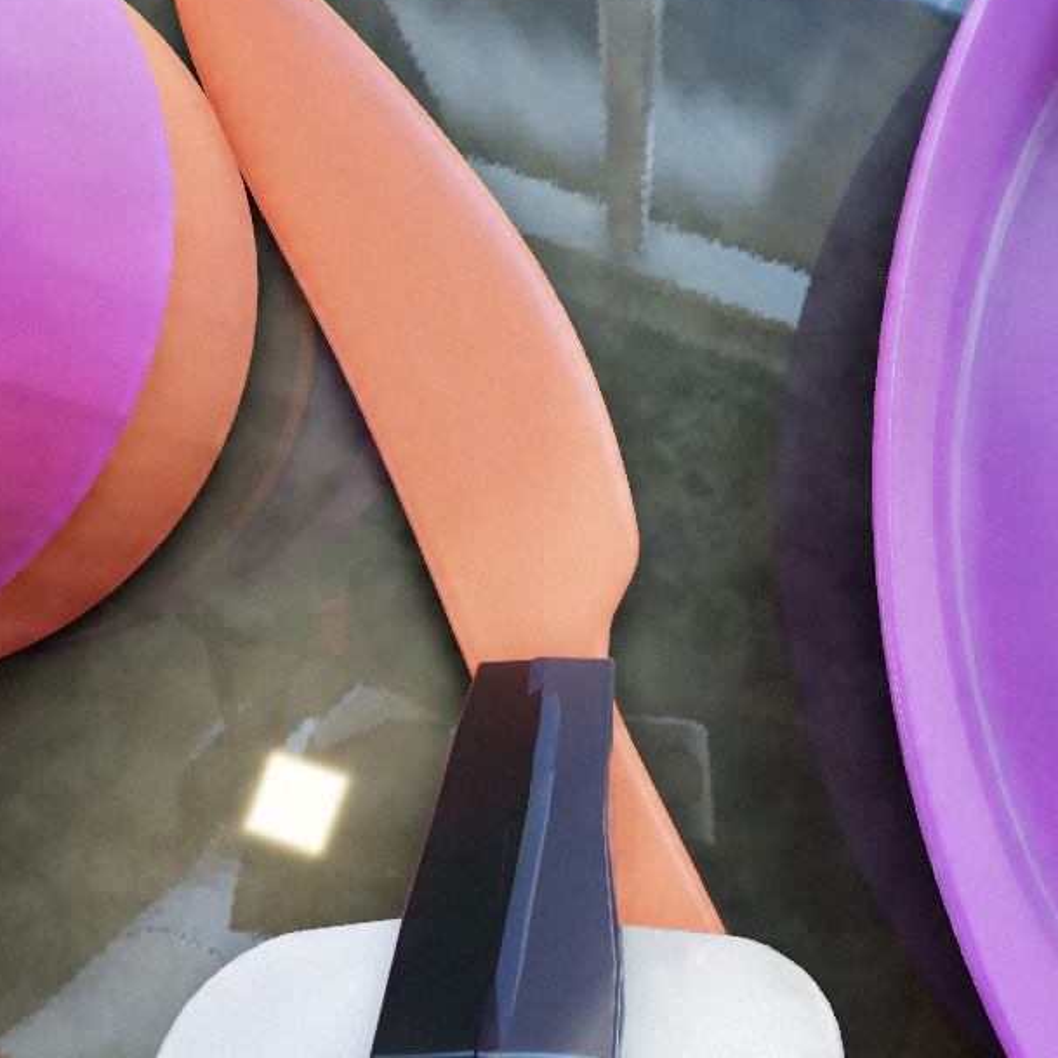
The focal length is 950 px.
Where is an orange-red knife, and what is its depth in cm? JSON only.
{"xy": [299, 120], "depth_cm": 9.2}
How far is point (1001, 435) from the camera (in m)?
0.090
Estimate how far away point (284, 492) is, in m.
0.093
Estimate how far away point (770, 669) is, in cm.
9.2
